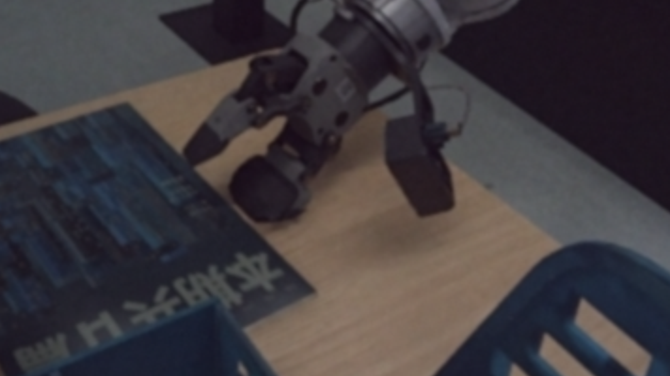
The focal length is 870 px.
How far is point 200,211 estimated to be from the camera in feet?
2.014

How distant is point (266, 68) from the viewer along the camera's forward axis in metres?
0.560

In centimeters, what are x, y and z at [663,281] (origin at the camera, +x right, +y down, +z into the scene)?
(7.0, 2.0, 19.1)

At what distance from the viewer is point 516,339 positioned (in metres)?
0.242

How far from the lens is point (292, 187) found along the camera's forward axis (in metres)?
0.614

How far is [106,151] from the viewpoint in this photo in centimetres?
66.0

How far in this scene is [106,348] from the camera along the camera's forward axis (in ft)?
1.328

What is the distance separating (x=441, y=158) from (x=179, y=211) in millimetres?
187

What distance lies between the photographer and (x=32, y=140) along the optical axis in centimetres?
66.3

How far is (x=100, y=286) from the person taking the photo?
55.0cm

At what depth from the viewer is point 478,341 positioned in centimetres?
25.5

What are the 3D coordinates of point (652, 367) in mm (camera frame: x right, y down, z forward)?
(71, 40, 203)

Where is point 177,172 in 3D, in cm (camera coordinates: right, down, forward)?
(-11.7, -1.2, 64.8)
